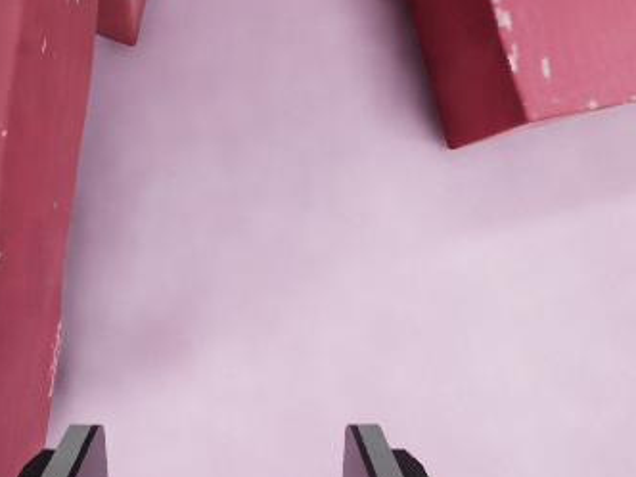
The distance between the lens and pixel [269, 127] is 201 mm.
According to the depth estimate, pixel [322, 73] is 204 mm from the camera.
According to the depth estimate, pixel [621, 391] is 225 mm from the camera.
